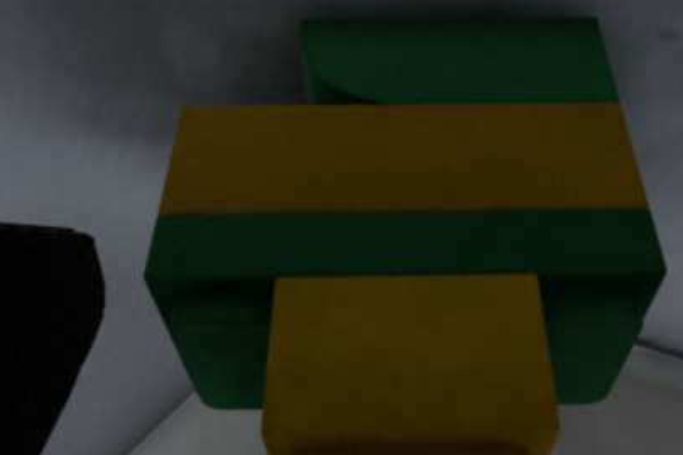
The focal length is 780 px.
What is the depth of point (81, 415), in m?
0.246
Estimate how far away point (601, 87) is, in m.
0.116
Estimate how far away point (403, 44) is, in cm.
12.2
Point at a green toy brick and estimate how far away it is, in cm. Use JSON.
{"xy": [590, 312], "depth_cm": 9.5}
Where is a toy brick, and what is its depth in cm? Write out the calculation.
Position in the image: (225, 178)
Edges: (169, 160), (635, 155)
Apparent span = √((635 - 169)² + (160 - 155)²) = 466 px
True span ≈ 6.4 cm
Depth = focal length · true span / apparent span = 780 · 6.4 / 466 = 10.7 cm
